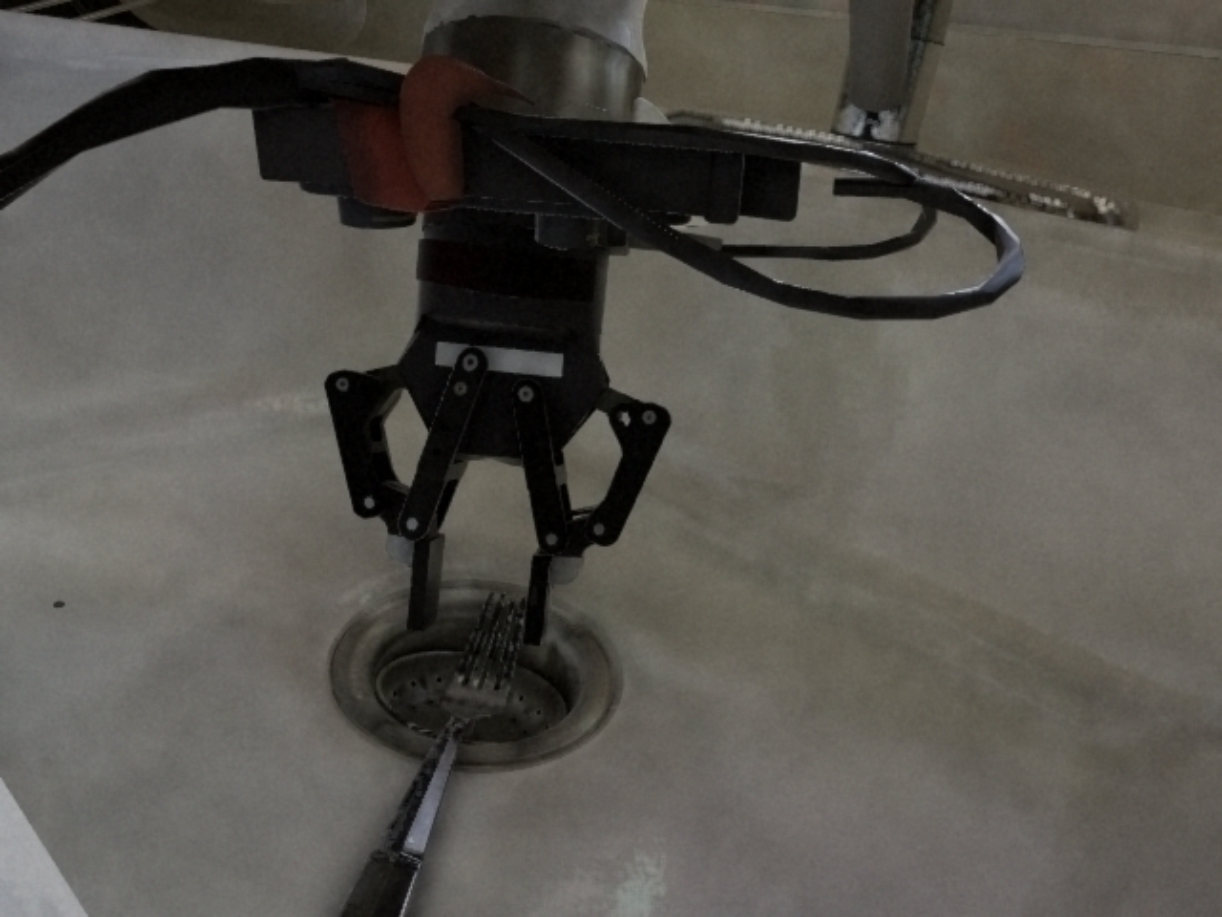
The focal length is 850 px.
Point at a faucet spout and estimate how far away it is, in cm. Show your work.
Position in the image: (883, 46)
Endpoints: (849, 55), (910, 56)
Size in the image = √((910 − 849)² + (56 − 55)²) = 61 px
Real size ≈ 2.7 cm
Depth = focal length × real size ÷ size in the image = 850 × 2.7 ÷ 61 = 37.6 cm
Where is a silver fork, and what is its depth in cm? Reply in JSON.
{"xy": [430, 782], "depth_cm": 27.9}
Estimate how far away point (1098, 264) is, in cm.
34.2
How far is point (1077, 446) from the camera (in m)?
0.355
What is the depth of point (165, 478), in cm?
42.2
